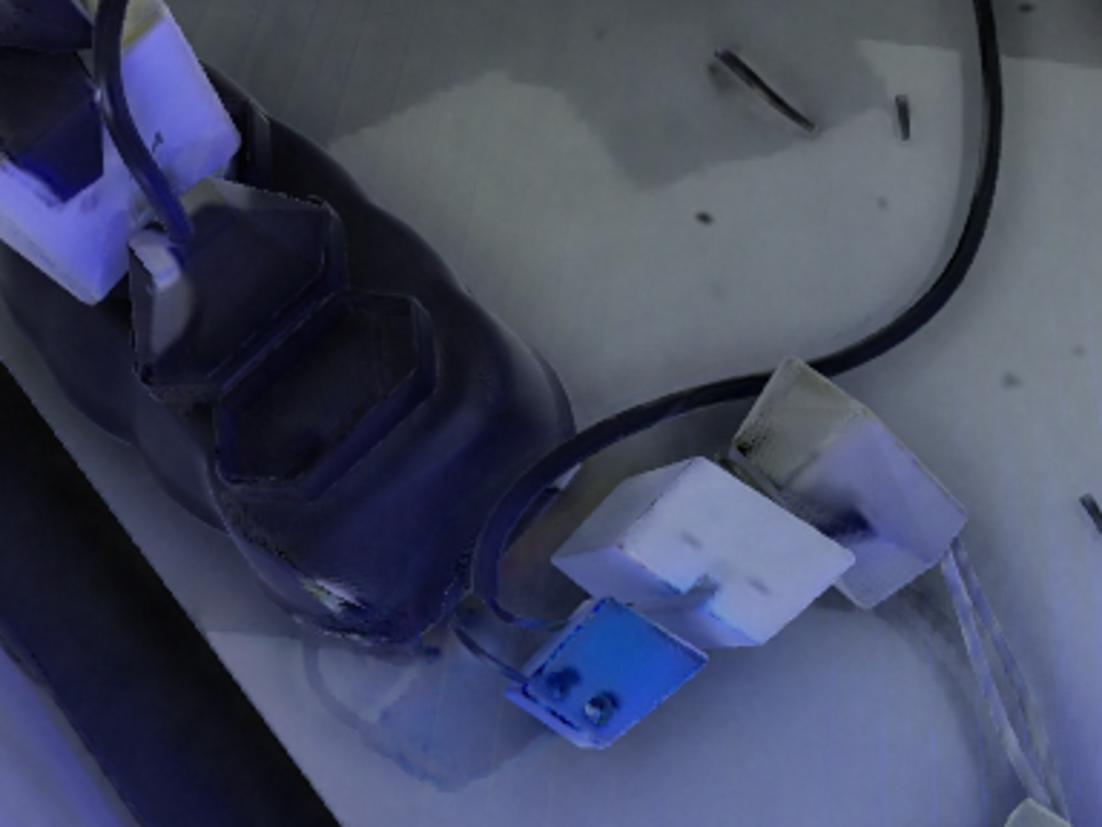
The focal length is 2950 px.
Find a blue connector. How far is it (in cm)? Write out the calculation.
Location: (629, 667)
Edges: (551, 727), (655, 623)
Size in pixels = √((655 − 551)² + (727 − 623)²) = 147 px
Physical size ≈ 2.1 cm
Depth = focal length × physical size ÷ size in pixels = 2950 × 2.1 ÷ 147 = 42.1 cm
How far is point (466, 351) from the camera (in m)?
0.417
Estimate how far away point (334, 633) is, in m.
0.429
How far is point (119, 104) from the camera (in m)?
0.377
